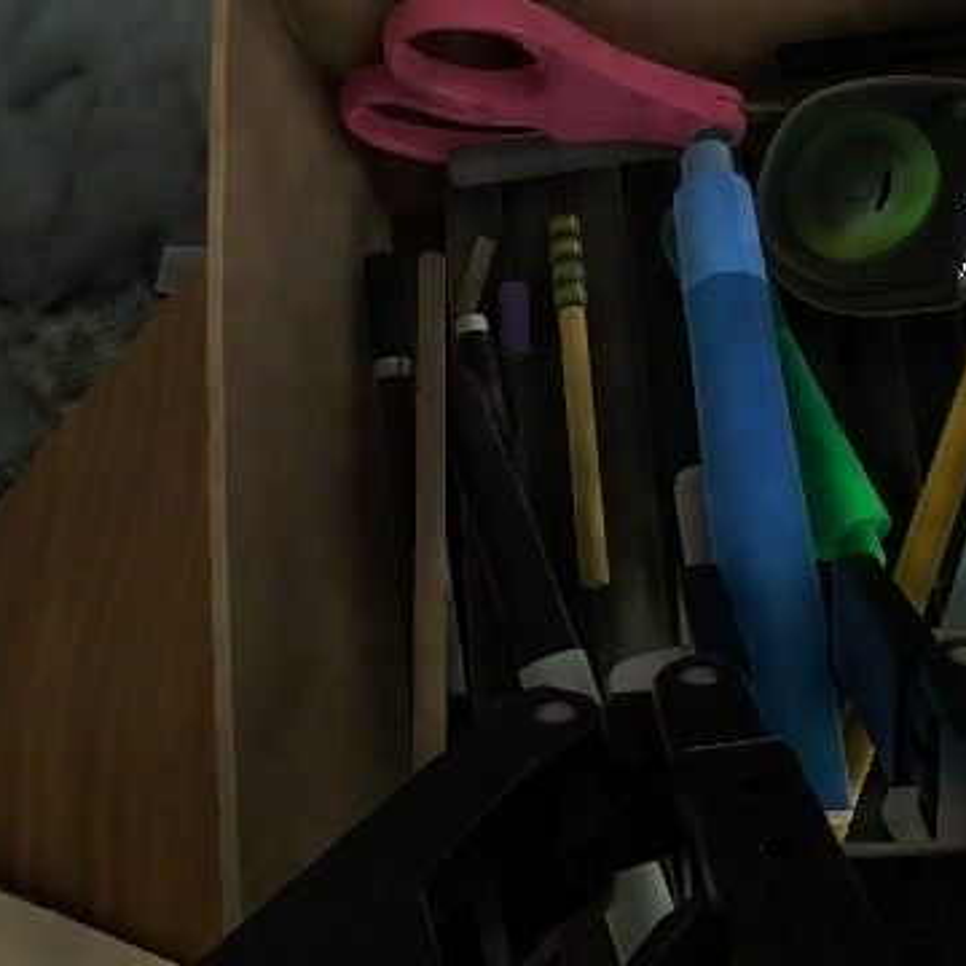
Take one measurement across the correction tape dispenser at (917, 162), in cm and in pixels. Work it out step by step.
True size ≈ 4.7 cm
Edges: (901, 313), (927, 75)
Apparent size = √((927 - 901)² + (313 - 75)²) = 239 px
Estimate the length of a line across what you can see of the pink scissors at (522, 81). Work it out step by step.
True size ≈ 7.7 cm
Edges: (344, 81), (713, 81)
Apparent size = 713 - 344 = 369 px
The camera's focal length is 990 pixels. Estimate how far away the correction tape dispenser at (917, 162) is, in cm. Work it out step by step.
Depth = focal length · true size / apparent size = 990 · 4.7 / 239 = 19.5 cm
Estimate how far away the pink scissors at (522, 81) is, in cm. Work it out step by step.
Depth = focal length · true size / apparent size = 990 · 7.7 / 369 = 20.7 cm
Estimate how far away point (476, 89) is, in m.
0.204
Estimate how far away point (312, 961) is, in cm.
8.4
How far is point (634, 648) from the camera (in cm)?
20.8
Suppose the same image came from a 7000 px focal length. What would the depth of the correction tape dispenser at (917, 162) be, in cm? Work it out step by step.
Depth = focal length · true size / apparent size = 7000 · 4.7 / 239 = 137.7 cm
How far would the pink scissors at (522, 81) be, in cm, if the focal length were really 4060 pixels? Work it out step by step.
Depth = focal length · true size / apparent size = 4060 · 7.7 / 369 = 84.7 cm
